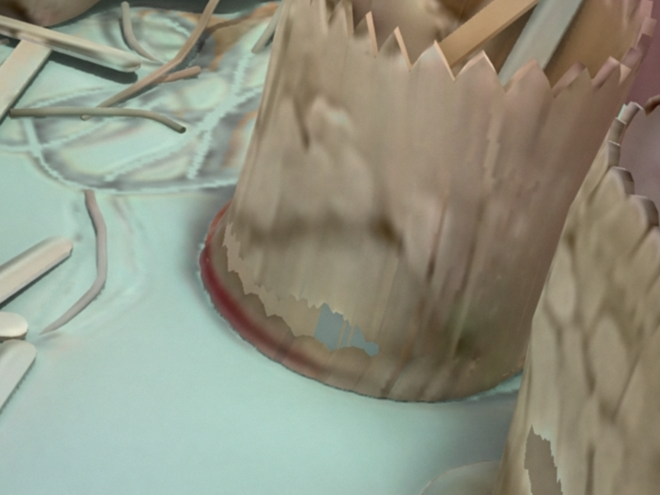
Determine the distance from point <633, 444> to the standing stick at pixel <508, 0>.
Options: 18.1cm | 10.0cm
18.1cm

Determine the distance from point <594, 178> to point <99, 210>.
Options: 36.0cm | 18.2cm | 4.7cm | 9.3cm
18.2cm

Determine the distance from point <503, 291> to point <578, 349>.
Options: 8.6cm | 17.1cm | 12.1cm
8.6cm

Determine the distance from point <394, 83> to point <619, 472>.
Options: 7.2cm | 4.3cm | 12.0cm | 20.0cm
12.0cm

